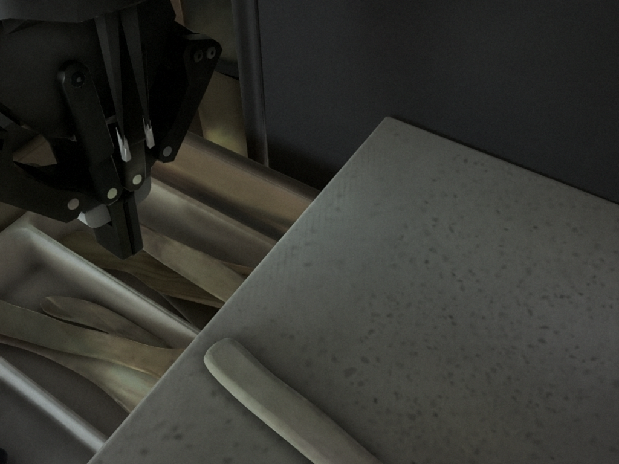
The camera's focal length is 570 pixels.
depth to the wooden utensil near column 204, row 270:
16.9 inches
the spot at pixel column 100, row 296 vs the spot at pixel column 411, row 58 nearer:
the spot at pixel column 411, row 58
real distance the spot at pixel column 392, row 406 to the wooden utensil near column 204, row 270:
8.4 inches
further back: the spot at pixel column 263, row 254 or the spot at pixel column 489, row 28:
the spot at pixel column 263, row 254
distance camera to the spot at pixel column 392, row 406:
10.2 inches
